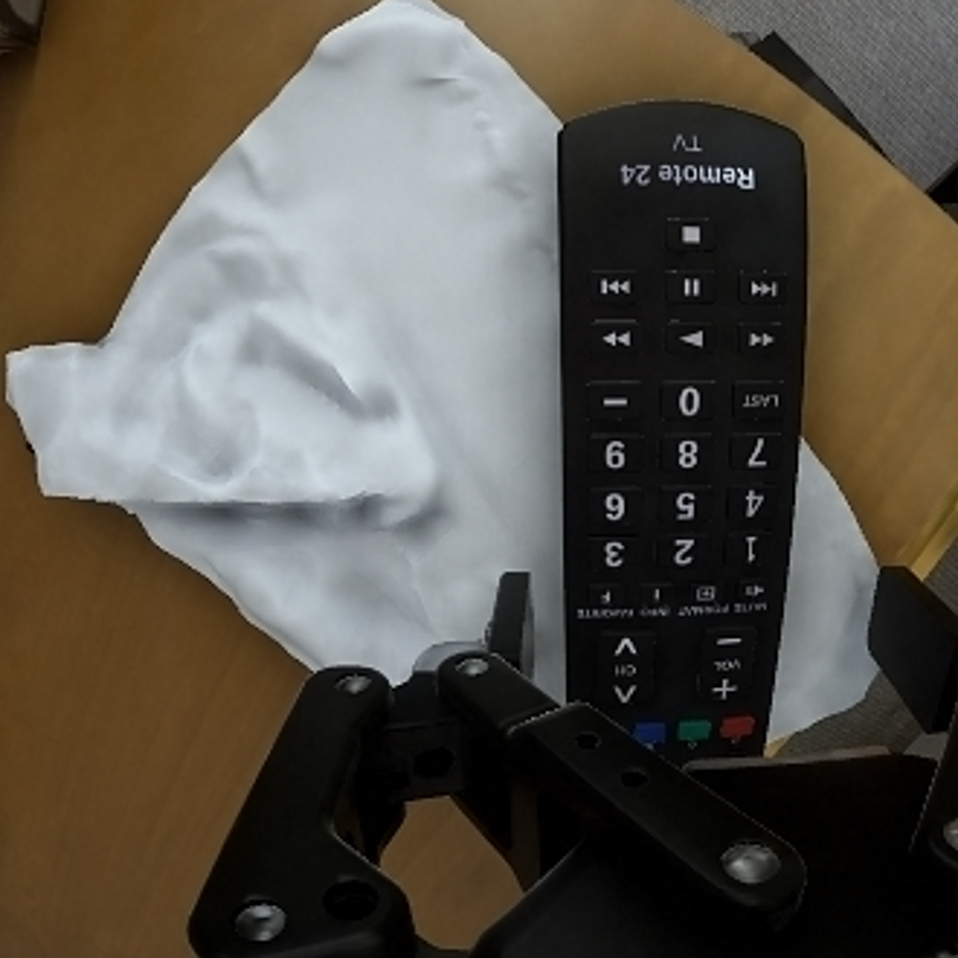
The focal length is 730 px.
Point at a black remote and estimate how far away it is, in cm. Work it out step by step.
Location: (669, 448)
Endpoints: (560, 434), (801, 434)
Size in the image = 801 − 560 = 241 px
Real size ≈ 4.9 cm
Distance from the camera = focal length × real size / size in the image = 730 × 4.9 / 241 = 14.8 cm
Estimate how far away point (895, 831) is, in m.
0.07
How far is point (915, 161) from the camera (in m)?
0.83
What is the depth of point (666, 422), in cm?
14.2
